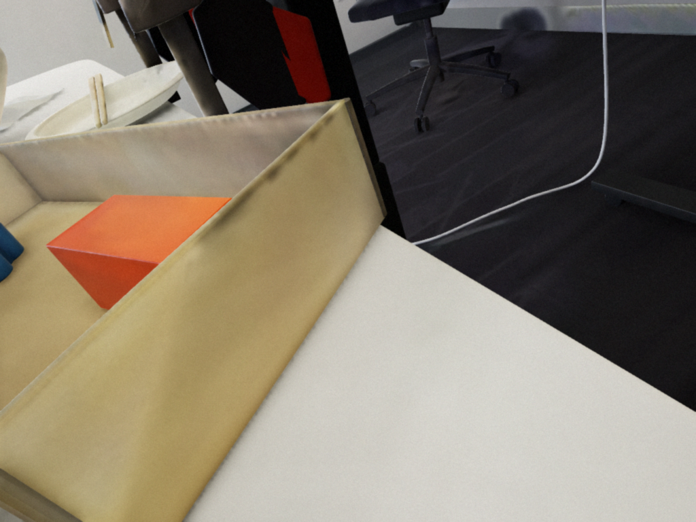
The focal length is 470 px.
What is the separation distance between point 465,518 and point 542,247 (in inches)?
48.11

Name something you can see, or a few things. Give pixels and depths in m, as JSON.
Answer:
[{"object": "chopstick", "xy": [103, 104], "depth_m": 0.361}, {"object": "white napkin", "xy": [14, 106], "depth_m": 0.574}, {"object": "chair", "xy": [378, 11], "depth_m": 1.710}]

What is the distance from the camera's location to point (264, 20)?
299 millimetres

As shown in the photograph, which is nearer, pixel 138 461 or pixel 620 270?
pixel 138 461

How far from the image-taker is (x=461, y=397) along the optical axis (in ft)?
0.332

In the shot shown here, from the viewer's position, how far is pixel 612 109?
5.277ft

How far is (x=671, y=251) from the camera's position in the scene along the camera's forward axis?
1068 millimetres

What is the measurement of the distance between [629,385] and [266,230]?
8.4cm

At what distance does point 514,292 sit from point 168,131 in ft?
3.452

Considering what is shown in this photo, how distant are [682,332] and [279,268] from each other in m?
1.046

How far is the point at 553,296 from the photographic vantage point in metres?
1.073

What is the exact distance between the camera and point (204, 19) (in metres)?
0.287

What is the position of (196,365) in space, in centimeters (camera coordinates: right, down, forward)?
(-3.2, 2.2, 9.8)

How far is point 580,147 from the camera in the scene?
149.2 centimetres

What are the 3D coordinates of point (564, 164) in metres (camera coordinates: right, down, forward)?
(0.670, -0.300, 1.449)

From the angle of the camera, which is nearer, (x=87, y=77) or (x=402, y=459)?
(x=402, y=459)

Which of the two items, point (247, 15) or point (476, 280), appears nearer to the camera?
point (247, 15)

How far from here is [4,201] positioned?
0.872ft
